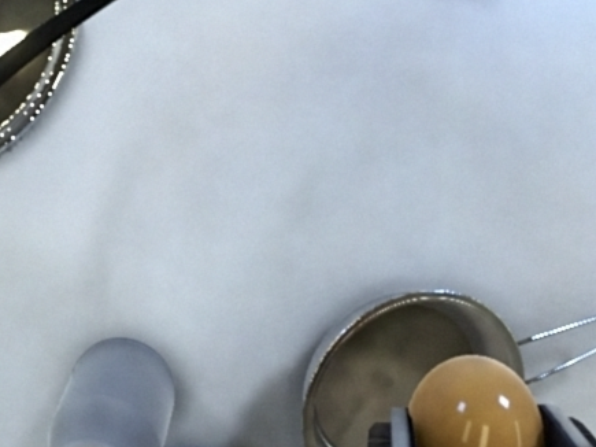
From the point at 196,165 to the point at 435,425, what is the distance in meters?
0.125

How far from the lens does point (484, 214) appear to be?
211mm

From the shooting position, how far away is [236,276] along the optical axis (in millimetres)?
193

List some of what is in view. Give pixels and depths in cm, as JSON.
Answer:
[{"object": "grey cylinder", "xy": [113, 379], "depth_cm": 14.9}]

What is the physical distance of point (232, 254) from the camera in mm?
192

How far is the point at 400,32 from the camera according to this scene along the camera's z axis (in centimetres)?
19.8

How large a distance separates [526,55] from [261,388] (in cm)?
19.2

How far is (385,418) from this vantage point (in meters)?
0.207

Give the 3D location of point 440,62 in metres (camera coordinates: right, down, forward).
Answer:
(0.059, -0.071, 0.202)

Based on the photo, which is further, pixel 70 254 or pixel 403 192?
pixel 403 192

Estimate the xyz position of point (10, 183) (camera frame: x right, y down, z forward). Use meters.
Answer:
(-0.112, -0.020, 0.173)

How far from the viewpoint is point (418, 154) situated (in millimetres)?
203

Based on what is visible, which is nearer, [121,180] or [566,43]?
[121,180]

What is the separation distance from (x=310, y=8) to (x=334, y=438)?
0.594 ft

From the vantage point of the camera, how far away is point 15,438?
0.584 ft

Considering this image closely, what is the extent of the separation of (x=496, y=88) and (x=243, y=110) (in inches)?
4.38

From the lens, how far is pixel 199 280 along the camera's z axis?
7.48 inches
